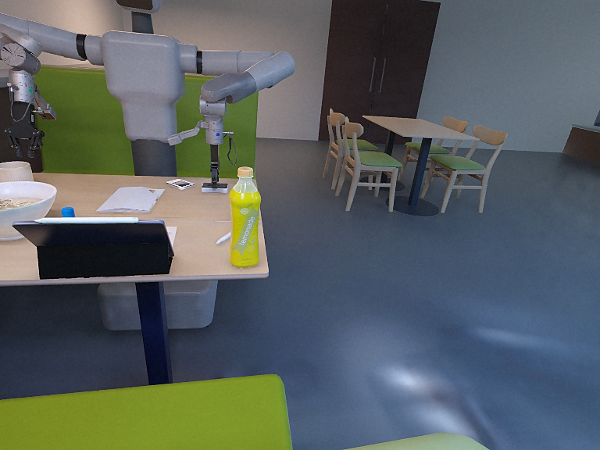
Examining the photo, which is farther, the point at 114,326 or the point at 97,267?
the point at 114,326

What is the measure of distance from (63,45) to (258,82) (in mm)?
690

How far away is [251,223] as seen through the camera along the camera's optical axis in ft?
2.503

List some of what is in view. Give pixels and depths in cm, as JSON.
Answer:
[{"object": "white paper sheets", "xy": [126, 197], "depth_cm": 110.2}, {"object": "black tablet", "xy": [73, 241], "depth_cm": 69.4}, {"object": "stylus", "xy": [73, 221], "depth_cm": 62.7}, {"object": "yellow drink bottle", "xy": [244, 244], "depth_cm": 77.8}]

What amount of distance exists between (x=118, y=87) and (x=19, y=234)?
67.1 centimetres

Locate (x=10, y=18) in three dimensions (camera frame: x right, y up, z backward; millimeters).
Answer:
(-924, 659, -1118)

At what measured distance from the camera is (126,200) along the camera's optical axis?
1.074 m

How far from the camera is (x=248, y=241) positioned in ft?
2.551

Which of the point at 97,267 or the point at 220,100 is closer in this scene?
the point at 97,267

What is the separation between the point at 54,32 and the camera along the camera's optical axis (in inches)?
46.69

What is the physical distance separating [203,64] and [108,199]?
0.611m

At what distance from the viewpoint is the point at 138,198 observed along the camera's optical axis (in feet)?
3.622

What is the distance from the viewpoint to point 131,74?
1248mm

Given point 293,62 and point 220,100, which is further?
point 293,62

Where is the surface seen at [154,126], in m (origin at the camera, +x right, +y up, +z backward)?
(-0.561, 0.381, -1.350)

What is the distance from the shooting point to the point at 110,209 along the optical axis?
3.377 ft

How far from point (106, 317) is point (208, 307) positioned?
1.415 ft

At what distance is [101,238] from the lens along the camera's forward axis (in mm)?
698
